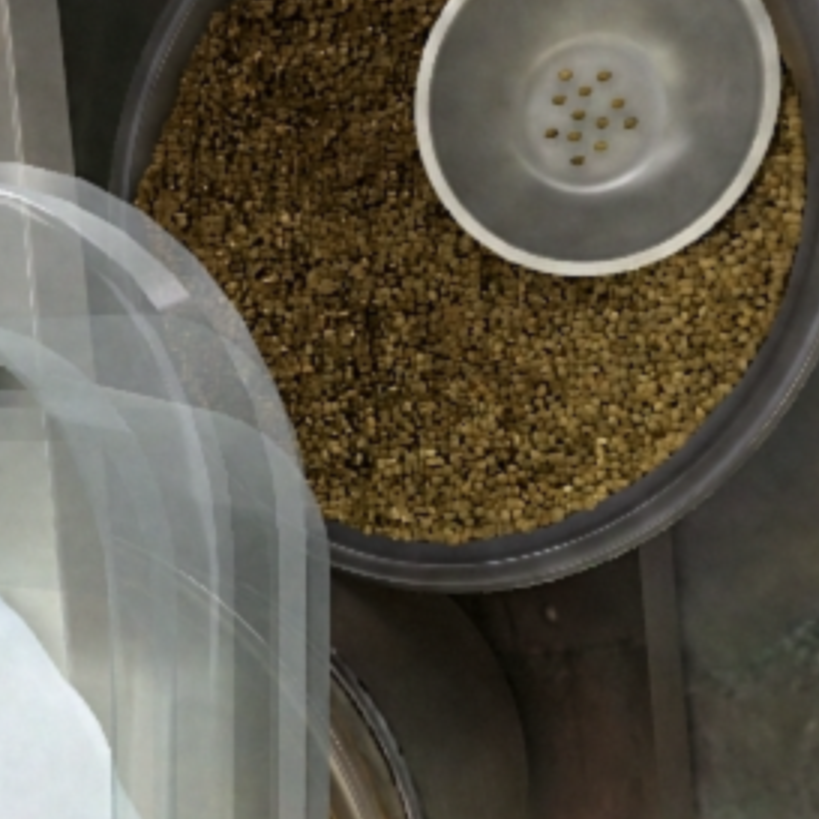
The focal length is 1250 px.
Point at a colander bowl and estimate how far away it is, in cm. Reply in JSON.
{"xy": [631, 211], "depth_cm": 95.4}
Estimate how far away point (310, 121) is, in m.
1.022
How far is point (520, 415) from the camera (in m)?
0.936
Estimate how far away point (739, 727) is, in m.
1.154
